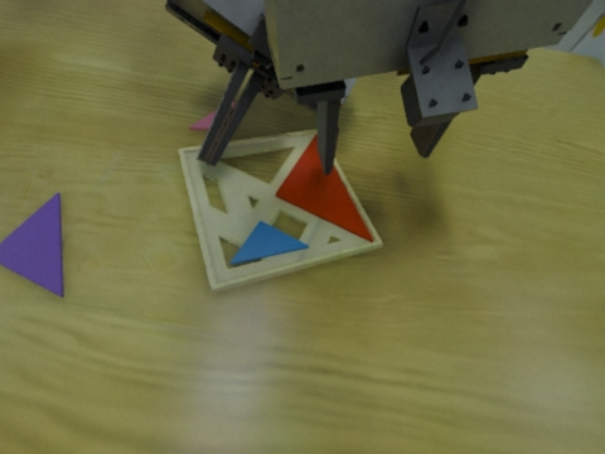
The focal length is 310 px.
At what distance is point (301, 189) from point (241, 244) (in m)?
0.068

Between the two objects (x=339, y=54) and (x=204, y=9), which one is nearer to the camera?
(x=339, y=54)

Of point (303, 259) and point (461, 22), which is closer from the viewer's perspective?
point (461, 22)

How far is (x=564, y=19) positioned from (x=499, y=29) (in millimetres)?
32

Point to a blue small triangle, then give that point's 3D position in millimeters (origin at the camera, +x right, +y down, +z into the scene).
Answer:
(279,241), at (-18, 10, 223)

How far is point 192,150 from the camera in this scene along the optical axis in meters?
0.254

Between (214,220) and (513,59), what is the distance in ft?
0.672

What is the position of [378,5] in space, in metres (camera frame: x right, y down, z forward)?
(0.031, -0.092, 0.131)

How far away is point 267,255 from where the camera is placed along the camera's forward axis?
0.707ft

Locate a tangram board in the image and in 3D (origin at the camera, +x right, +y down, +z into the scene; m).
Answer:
(193, 169), at (-0.090, -0.047, 0.247)

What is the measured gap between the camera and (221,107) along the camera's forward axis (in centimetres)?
22.4

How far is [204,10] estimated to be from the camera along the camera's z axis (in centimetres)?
21.1

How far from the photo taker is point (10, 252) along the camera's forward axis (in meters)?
0.184

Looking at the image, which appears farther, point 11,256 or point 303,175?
point 303,175

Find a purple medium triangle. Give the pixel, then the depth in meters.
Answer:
(43, 246), 0.190 meters

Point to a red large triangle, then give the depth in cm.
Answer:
[328,192], 25.5 cm

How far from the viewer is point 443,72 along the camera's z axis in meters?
0.150

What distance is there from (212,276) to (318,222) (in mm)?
90

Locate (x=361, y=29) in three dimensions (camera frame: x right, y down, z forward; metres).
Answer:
(0.025, -0.087, 0.139)

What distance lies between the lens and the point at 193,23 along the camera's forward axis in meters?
0.225

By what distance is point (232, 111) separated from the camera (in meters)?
0.231
